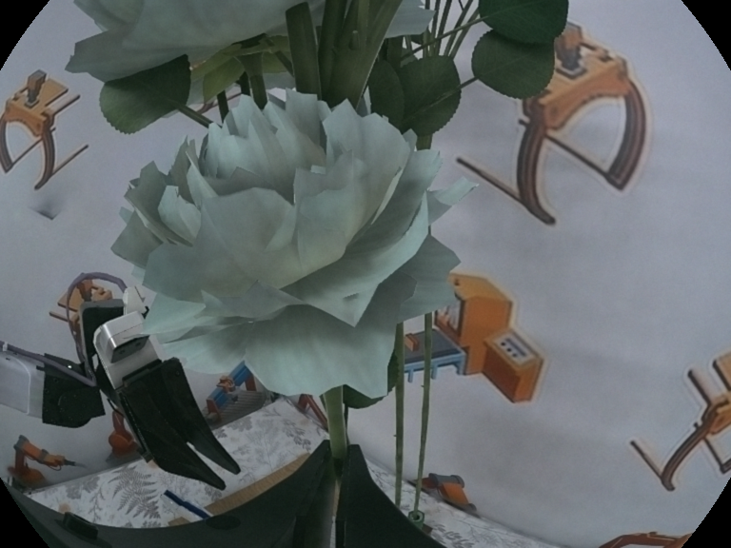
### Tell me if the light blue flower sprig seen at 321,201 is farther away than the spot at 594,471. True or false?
false

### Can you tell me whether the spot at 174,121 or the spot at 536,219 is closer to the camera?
the spot at 536,219

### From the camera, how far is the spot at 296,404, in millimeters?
~619mm

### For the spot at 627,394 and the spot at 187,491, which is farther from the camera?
the spot at 187,491

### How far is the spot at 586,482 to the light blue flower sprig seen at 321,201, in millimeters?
~419mm

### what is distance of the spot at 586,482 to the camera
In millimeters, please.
~210mm

